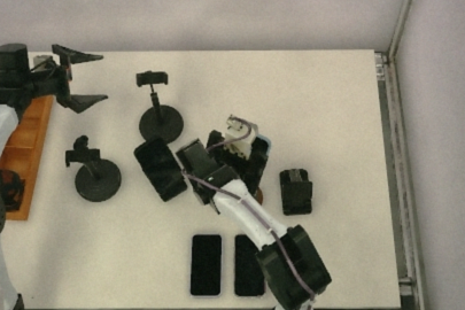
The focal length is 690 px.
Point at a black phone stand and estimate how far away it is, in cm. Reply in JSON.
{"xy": [301, 192], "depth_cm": 159.8}
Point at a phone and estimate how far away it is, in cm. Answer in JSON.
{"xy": [162, 179], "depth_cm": 161.8}
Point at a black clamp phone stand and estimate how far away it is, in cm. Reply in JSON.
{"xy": [102, 186], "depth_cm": 166.4}
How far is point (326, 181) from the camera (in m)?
1.69
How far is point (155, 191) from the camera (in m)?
1.68
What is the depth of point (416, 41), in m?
1.68
